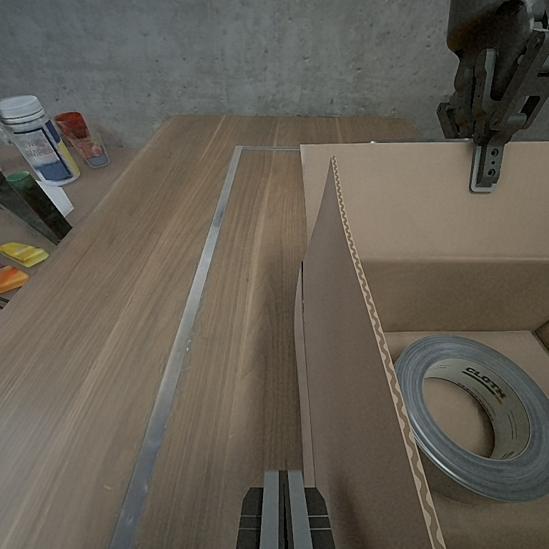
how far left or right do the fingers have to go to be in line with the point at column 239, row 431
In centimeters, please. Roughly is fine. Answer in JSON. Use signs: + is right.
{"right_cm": -4}

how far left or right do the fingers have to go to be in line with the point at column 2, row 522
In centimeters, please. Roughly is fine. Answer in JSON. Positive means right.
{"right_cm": -24}

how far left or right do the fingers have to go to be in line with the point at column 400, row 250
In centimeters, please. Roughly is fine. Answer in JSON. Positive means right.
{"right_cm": 11}

